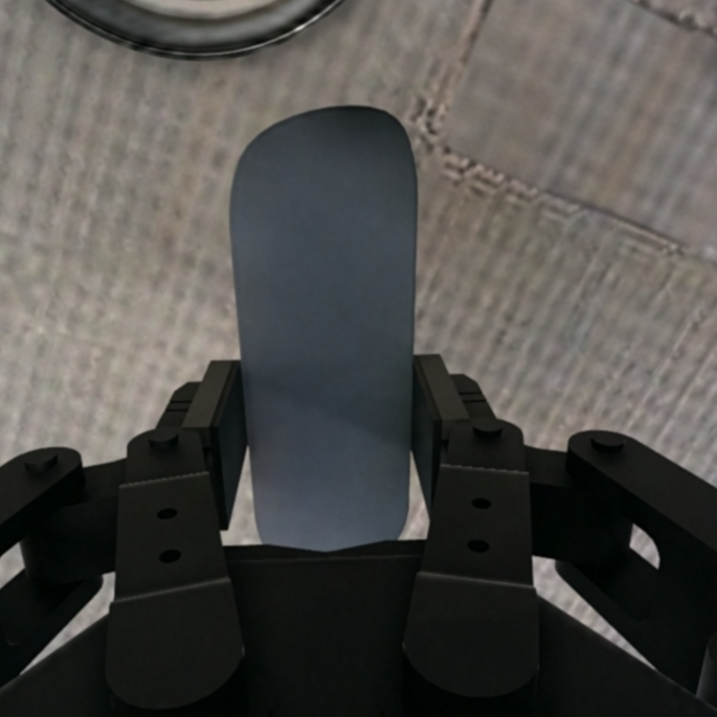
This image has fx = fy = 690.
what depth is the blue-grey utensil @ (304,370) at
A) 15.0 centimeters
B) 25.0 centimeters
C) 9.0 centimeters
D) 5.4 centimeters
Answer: A) 15.0 centimeters
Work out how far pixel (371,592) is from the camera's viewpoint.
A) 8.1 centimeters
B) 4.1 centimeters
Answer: A) 8.1 centimeters
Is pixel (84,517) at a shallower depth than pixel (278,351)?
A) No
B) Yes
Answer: B) Yes
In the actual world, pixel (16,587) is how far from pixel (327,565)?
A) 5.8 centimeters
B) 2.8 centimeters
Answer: A) 5.8 centimeters
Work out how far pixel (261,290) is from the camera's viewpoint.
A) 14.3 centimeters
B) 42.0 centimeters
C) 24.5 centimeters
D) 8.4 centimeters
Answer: A) 14.3 centimeters
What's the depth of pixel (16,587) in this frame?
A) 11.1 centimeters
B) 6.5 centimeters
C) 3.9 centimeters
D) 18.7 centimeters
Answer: A) 11.1 centimeters
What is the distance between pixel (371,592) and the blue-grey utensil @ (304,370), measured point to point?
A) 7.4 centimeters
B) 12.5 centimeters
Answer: A) 7.4 centimeters
